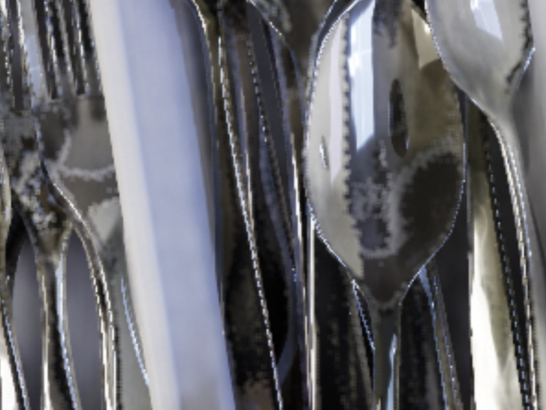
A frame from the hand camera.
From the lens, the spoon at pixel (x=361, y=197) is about 25.3 cm away.
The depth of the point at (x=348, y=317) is 25.8 cm.
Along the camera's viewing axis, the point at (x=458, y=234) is 27.0 cm out.
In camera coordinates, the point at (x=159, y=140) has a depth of 23.6 cm.
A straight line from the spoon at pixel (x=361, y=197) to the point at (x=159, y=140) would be 4.5 cm long.
